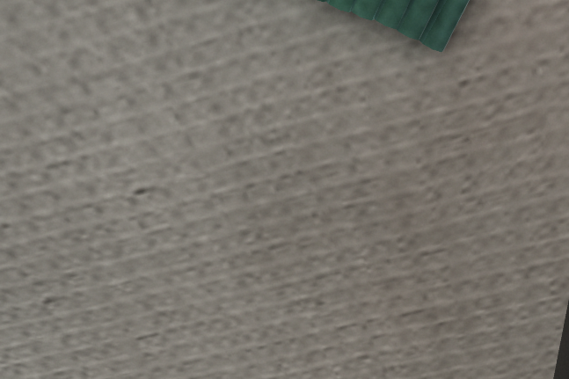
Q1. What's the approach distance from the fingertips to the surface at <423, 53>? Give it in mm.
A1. about 134 millimetres

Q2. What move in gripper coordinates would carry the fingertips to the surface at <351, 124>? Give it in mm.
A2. 14 millimetres to the right, 35 millimetres down and 134 millimetres forward

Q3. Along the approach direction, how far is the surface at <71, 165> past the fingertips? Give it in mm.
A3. about 134 millimetres

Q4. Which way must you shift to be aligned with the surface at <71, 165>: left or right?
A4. left

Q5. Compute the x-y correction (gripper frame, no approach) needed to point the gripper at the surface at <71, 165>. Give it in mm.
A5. 70 millimetres to the left and 49 millimetres down

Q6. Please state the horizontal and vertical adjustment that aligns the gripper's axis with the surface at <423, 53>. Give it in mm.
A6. 34 millimetres to the right and 13 millimetres down

